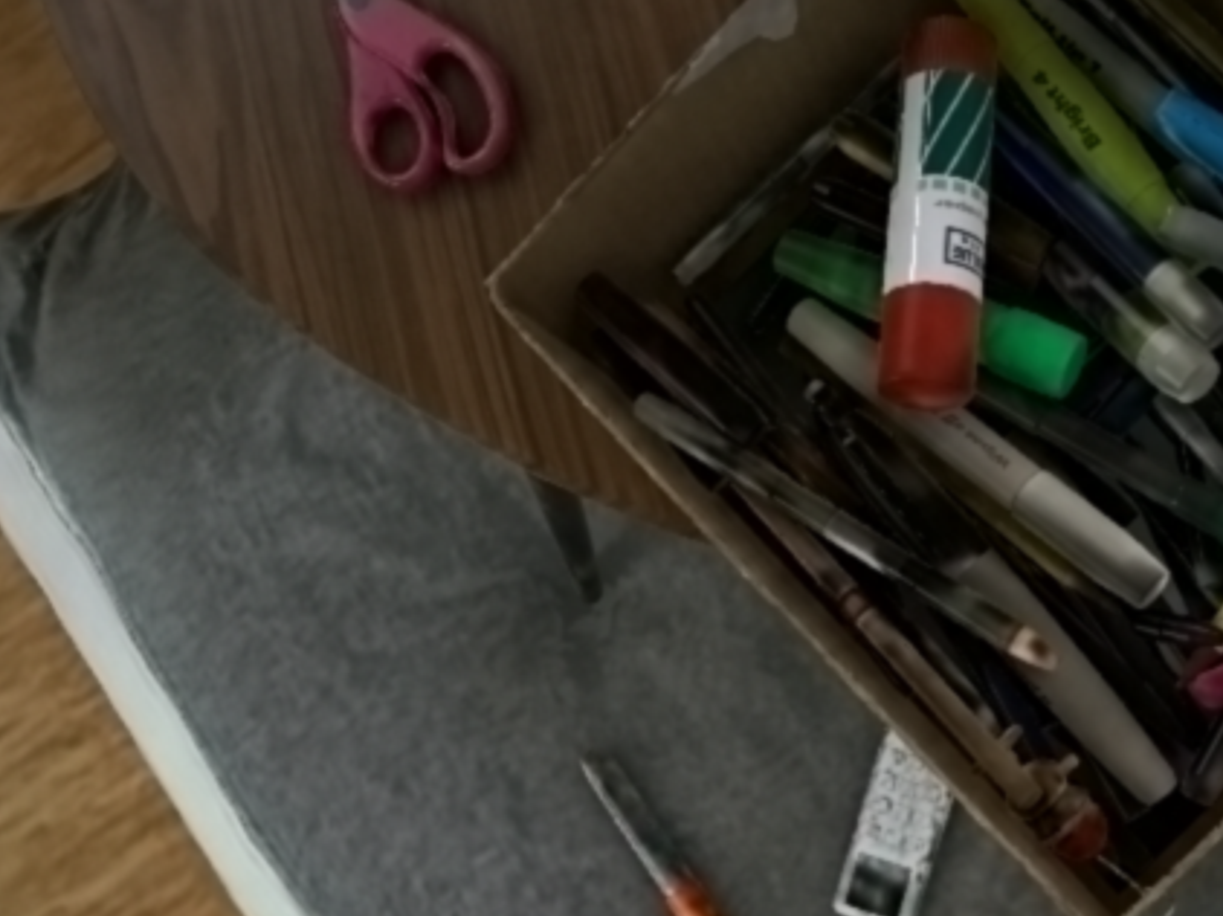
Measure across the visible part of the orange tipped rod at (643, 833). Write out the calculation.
Physical size ≈ 9.2 cm
Edge pixels: (589, 751), (680, 888)
Apparent size = √((680 − 589)² + (888 − 751)²) = 164 px
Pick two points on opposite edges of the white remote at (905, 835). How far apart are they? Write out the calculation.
Physical size ≈ 4.6 cm
Edge pixels: (858, 821), (938, 845)
Apparent size = √((938 − 858)² + (845 − 821)²) = 84 px
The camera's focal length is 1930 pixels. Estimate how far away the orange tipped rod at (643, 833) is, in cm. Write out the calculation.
Distance from the camera = focal length × physical size / apparent size = 1930 × 9.2 / 164 = 108.3 cm
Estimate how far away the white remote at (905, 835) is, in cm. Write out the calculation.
Distance from the camera = focal length × physical size / apparent size = 1930 × 4.6 / 84 = 105.7 cm
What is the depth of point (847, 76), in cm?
56.5
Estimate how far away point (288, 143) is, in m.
0.64
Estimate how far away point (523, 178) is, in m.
0.62
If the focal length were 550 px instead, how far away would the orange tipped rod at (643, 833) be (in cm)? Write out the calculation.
Distance from the camera = focal length × physical size / apparent size = 550 × 9.2 / 164 = 30.9 cm
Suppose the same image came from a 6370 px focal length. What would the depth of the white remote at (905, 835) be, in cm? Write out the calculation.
Distance from the camera = focal length × physical size / apparent size = 6370 × 4.6 / 84 = 348.8 cm
